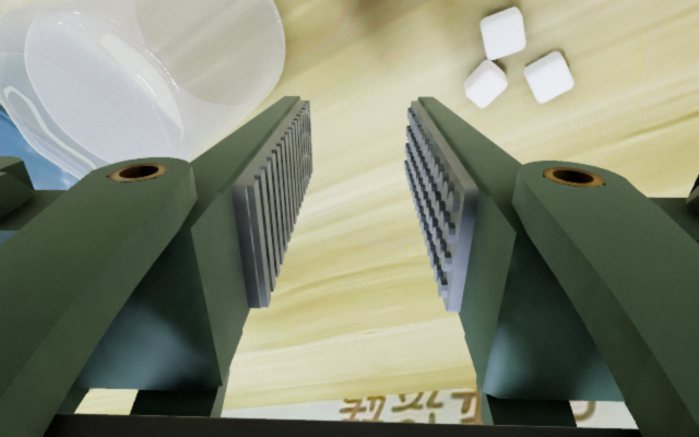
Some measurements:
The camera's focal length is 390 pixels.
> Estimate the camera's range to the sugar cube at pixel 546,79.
17.4 cm
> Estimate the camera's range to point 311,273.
31.1 cm
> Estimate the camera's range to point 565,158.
21.2 cm
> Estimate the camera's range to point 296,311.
34.9 cm
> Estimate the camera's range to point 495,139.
21.1 cm
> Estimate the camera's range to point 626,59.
17.6 cm
